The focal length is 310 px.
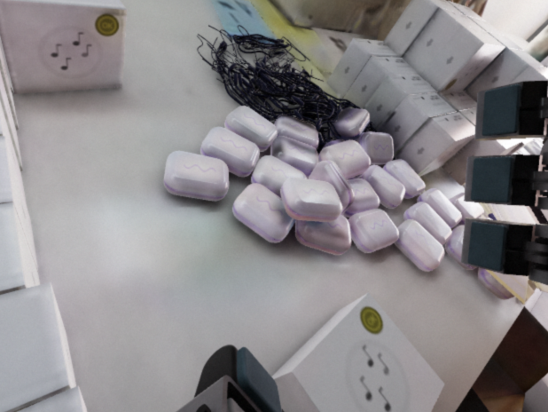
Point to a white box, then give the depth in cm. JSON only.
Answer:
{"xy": [398, 123], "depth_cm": 48.3}

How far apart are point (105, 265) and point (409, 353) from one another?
9.79 inches

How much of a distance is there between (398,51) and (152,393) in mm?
604

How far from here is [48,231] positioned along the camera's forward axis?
0.241 meters

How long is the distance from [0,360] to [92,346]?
0.095 m

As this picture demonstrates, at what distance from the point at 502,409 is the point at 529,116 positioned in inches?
44.79

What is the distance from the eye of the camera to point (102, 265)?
0.796ft

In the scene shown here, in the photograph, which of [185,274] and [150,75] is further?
[150,75]

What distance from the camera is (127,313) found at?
0.755ft

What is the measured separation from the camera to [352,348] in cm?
23.4

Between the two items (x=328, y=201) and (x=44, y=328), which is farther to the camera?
(x=328, y=201)

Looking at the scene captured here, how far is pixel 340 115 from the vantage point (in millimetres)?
470

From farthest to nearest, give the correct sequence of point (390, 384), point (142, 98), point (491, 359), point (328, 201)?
point (491, 359)
point (142, 98)
point (328, 201)
point (390, 384)

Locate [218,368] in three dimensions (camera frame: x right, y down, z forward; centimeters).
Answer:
(-1.9, 5.6, 10.9)

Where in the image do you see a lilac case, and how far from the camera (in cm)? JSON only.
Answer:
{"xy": [238, 151], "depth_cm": 34.3}

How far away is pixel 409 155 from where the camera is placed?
489 millimetres

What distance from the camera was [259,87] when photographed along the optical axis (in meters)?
0.438

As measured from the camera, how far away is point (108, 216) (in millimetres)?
267

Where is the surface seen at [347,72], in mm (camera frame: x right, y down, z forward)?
(126, -230, 541)
